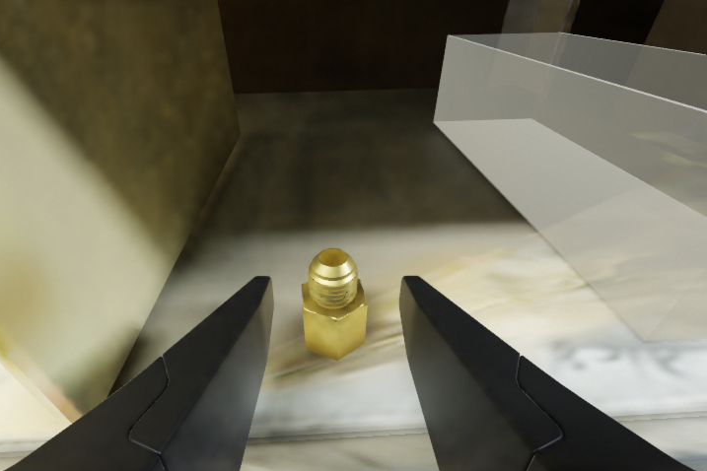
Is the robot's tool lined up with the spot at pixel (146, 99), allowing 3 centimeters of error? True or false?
False
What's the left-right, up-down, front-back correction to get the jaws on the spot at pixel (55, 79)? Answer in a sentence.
The spot at pixel (55, 79) is 6.6 centimeters to the left, 5.1 centimeters up and 1.4 centimeters forward.
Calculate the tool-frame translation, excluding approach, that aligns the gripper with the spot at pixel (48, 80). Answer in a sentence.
Move 6.6 centimeters to the left and 5.1 centimeters up to align with the spot at pixel (48, 80).
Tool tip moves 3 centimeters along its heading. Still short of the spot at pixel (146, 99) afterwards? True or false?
True
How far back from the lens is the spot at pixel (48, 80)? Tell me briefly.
Looks like 7.7 centimeters.
